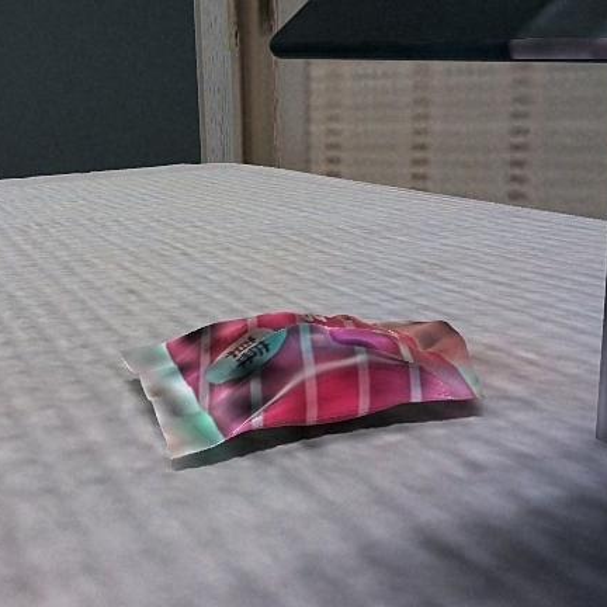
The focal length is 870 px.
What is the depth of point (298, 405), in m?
0.134
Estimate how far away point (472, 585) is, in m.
0.095
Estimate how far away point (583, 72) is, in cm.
52.1
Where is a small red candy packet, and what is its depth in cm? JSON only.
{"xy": [322, 367], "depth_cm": 13.7}
